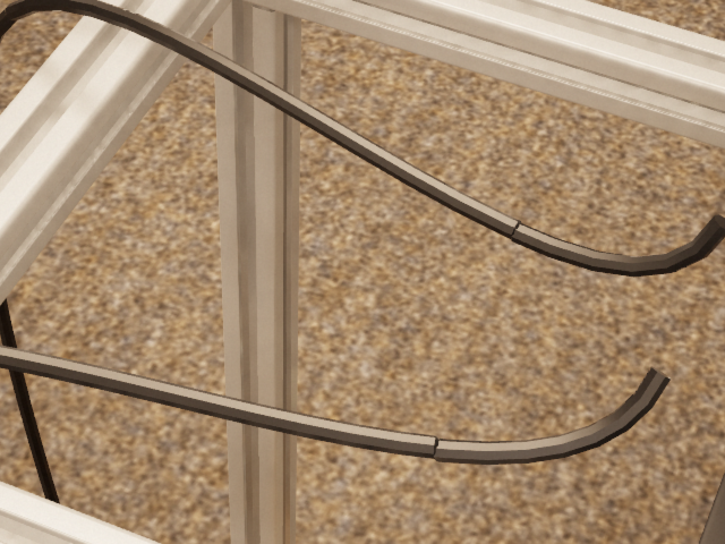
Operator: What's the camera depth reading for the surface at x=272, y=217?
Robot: 22.5 in
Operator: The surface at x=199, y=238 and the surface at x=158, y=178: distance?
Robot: 2.3 in
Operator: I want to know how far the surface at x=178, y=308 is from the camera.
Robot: 42.6 in
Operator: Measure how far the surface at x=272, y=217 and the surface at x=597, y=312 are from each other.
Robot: 21.5 in
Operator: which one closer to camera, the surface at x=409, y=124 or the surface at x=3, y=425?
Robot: the surface at x=3, y=425
